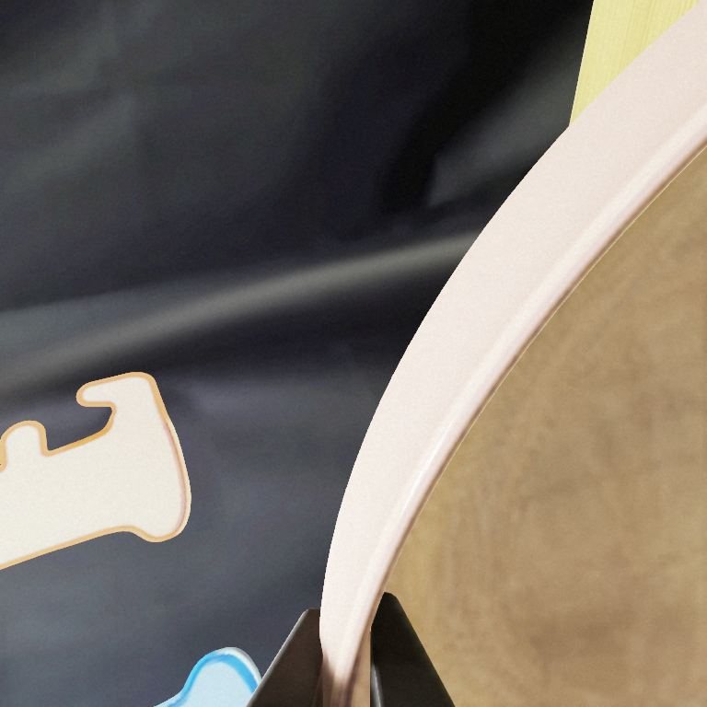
[INFO] less depth (the point at column 531, row 354 vs the point at column 639, row 121): The point at column 639, row 121
[INFO] dist the point at column 639, row 121 to the point at column 672, row 580: 0.104 meters
[INFO] Distance (the point at column 531, row 354, the point at column 376, row 652): 0.043 meters
[INFO] extra depth of the point at column 672, row 580 over the point at column 517, row 229: 0.071 meters
[INFO] d(the point at column 609, row 661, the point at column 553, row 404): 0.070 meters
[INFO] the point at column 553, row 404 distance to camera: 0.112 meters
[INFO] farther target (the point at column 376, row 652, the point at column 609, row 661): The point at column 609, row 661
